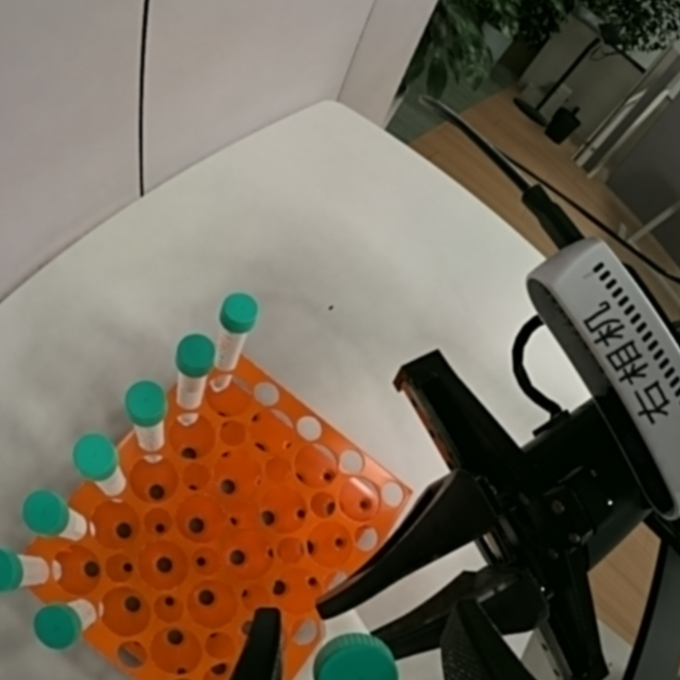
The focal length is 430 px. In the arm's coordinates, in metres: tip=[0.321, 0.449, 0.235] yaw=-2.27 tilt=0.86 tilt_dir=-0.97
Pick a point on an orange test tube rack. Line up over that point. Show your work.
Orange test tube rack: pixel (210, 449)
Going straight down, the gripper lands at: (245, 588)
Gap right in the image ≈ -0.030 m
Gap up in the image ≈ 0.099 m
Image right, in the arm's axes = (cos(yaw), sin(yaw)) = (cos(-2.27), sin(-2.27)) = (-0.644, -0.765)
Image up, in the arm's axes = (-sin(yaw), cos(yaw)) = (0.765, -0.644)
Move = gap right × image right + gap up × image up = -0.030 × (-0.644, -0.765) + 0.099 × (0.765, -0.644) = (0.095, -0.041) m
Goal = tip + move = (0.321, 0.449) + (0.095, -0.041) = (0.416, 0.408) m
Length of the move = √(0.095² + (-0.041)²) = 0.103 m
Lined up already (within 0.02 m)? 0.103 ≥ 0.02, so no
